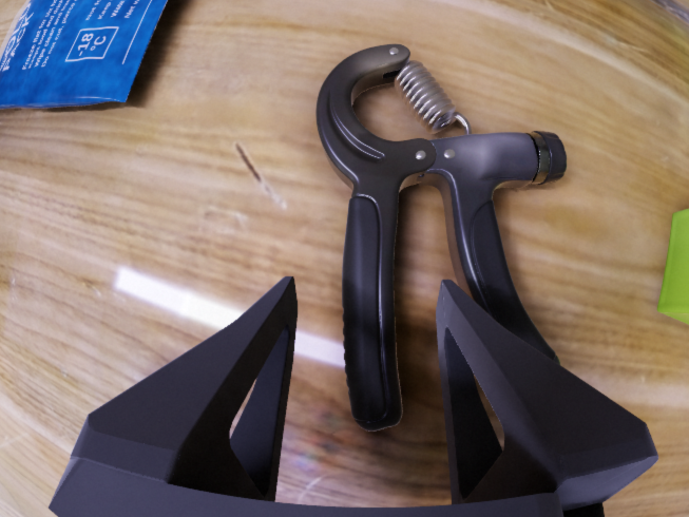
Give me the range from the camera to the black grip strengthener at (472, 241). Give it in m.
0.133

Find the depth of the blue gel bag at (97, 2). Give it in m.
0.155

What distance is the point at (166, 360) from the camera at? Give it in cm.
15.6

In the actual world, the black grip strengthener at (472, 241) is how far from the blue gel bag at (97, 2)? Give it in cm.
23.5

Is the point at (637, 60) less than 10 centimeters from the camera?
no

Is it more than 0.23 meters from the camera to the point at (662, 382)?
no

